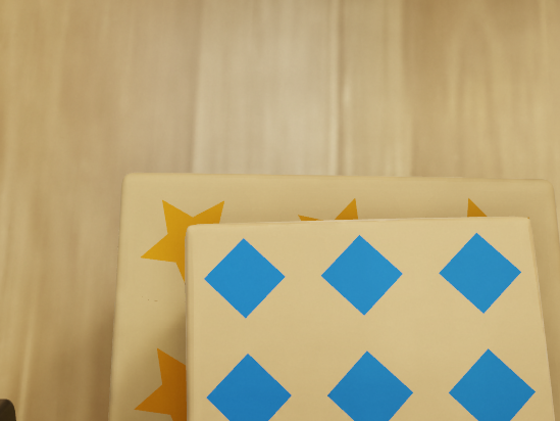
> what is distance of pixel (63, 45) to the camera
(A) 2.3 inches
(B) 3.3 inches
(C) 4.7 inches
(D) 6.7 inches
(D)
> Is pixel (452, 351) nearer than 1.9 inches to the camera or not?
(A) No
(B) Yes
(A)
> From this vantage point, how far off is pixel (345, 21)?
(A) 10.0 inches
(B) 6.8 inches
(B)
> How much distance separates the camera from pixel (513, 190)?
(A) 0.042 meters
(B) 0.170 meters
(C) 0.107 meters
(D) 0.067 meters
(C)
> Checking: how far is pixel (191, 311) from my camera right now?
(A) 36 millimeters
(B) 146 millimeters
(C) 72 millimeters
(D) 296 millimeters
(C)
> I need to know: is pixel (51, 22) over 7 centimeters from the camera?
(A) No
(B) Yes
(B)
